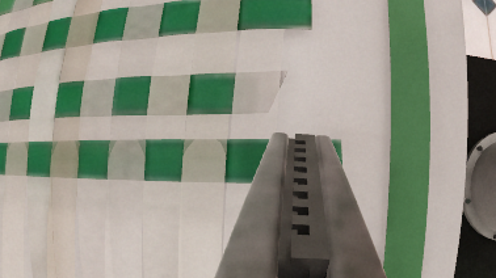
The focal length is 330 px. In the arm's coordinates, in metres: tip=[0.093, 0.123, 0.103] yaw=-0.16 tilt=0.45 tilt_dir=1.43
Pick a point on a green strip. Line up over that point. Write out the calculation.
Green strip: at (410, 156)
Going straight down, the gripper lands at: (295, 179)
Gap right in the image: about 0.045 m
Gap up in the image: about 0.012 m
Image right, in the arm's axes = (cos(yaw), sin(yaw)) = (cos(-0.16), sin(-0.16)) = (0.987, -0.159)
Image up, in the arm's axes = (-sin(yaw), cos(yaw)) = (0.159, 0.987)
Move = gap right * image right + gap up * image up = 0.045 * (0.987, -0.159) + 0.012 * (0.159, 0.987) = (0.046, 0.005) m
New position = tip + move = (0.093, 0.123) + (0.046, 0.005) = (0.139, 0.128) m
Length of the move = sqrt(0.046^2 + 0.005^2) = 0.046 m
Lined up already (within 0.02 m)? 0.046 >= 0.02, so no
